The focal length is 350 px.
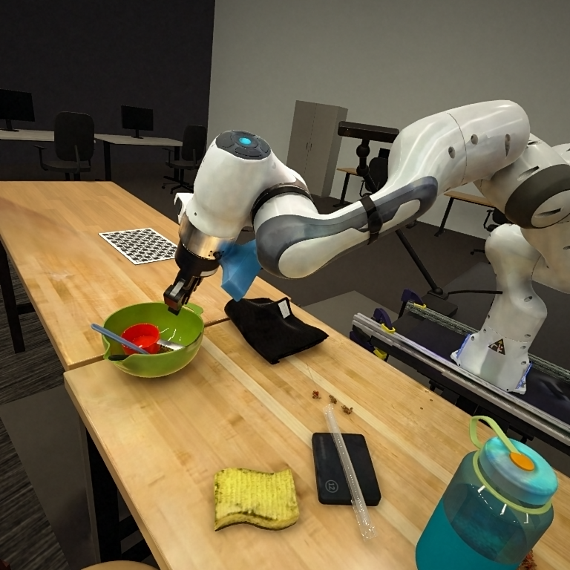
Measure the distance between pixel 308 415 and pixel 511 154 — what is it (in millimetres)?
534

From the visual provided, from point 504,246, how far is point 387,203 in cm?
51.8

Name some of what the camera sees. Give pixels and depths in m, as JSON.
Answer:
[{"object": "blue water bottle", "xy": [503, 537], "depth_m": 0.354}, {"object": "calibration board", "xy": [145, 250], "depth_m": 1.216}, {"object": "yellow sponge", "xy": [244, 494], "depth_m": 0.479}, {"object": "black flat case", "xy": [333, 475], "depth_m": 0.540}, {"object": "blue utensil", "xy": [118, 339], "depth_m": 0.650}, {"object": "clear wrapped utensil", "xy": [369, 528], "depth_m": 0.469}]

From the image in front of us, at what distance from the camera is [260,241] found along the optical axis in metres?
0.46

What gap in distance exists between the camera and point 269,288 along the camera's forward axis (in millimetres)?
1116

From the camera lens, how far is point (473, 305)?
1.38 m

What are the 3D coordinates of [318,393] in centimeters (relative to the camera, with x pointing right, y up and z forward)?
(6.6, -21.8, 71.1)

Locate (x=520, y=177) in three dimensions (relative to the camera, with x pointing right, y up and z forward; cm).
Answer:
(35.0, 16.0, 52.6)

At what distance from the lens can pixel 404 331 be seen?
112.3 cm

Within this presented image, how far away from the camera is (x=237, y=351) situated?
0.81m

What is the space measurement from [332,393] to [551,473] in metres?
0.41

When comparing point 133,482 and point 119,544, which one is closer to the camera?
point 133,482

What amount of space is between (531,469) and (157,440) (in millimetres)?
502

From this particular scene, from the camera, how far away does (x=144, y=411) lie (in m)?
0.61

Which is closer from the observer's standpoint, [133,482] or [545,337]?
[133,482]

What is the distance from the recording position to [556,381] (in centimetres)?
96.4

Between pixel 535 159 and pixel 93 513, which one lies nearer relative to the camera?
pixel 535 159

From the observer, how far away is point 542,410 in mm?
846
